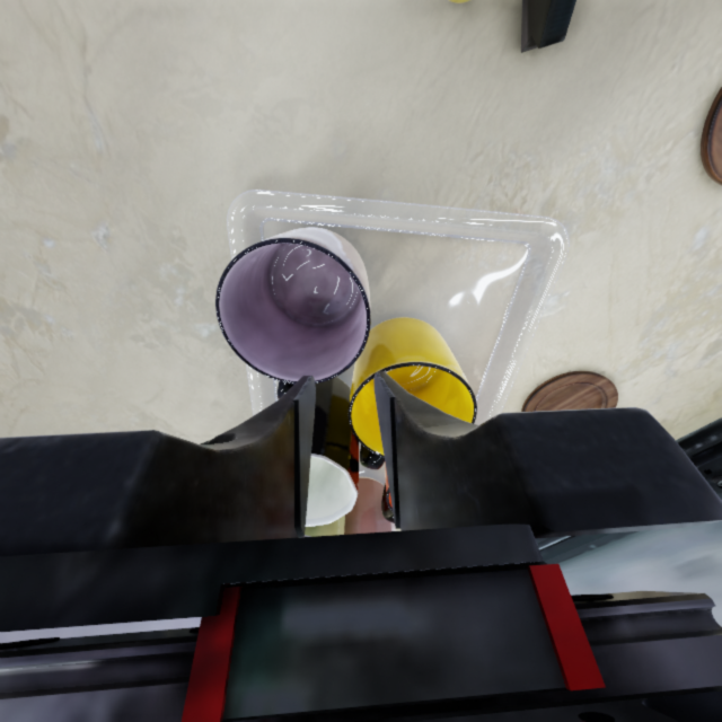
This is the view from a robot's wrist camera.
1. What is the Euclidean distance between point column 640, row 14 and the light purple cup located at column 319, row 323, in centimeters? Leave out the unit.
26.8
2. Would you say point column 117, row 218 or point column 640, row 14 is farther from the camera?
point column 117, row 218
3. Any idea how far point column 581, row 503 is from point column 117, row 218, in centimeters? Leave out the unit.
31.5
4. Less than 61 cm between the lens and the light purple cup located at column 319, row 323? Reply YES or NO.
YES
5. Please report the distance between the lens and point column 592, row 441. Give it in centimeters. Leave out the unit.
3.3
6. Please tell me the depth of point column 581, row 503 as seen from the camera. Give it in centimeters. Leave out the unit.
2.9
